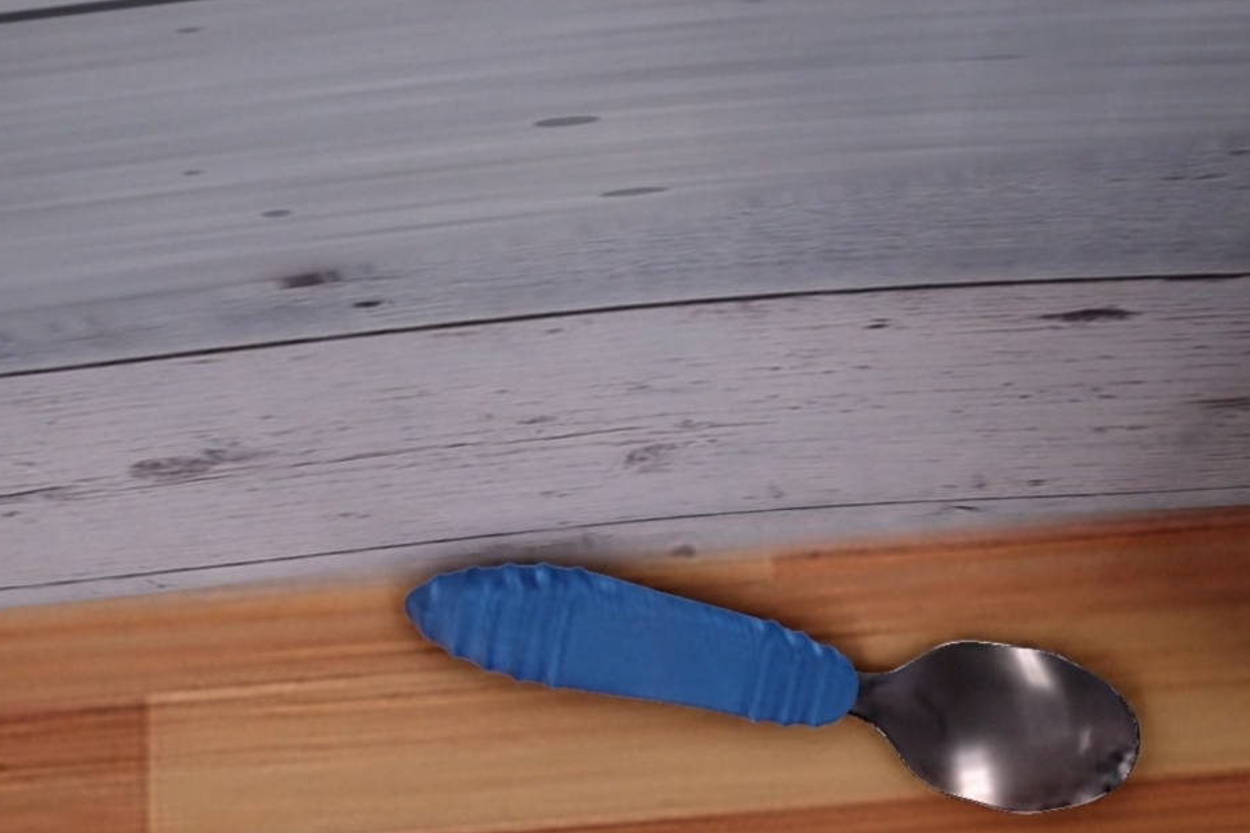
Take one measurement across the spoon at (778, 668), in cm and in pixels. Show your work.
True size ~ 13.5 cm
Opposite edges: (426, 581), (1136, 758)
Apparent size = sqrt((1136 - 426)**2 + (758 - 581)**2) = 732 px
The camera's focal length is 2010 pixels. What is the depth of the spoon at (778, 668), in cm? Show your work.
Distance from the camera = focal length * true size / apparent size = 2010 * 13.5 / 732 = 37.1 cm
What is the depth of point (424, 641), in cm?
38.4
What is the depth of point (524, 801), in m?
0.38
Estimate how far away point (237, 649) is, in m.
0.38
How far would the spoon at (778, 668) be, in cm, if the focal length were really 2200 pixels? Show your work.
Distance from the camera = focal length * true size / apparent size = 2200 * 13.5 / 732 = 40.6 cm
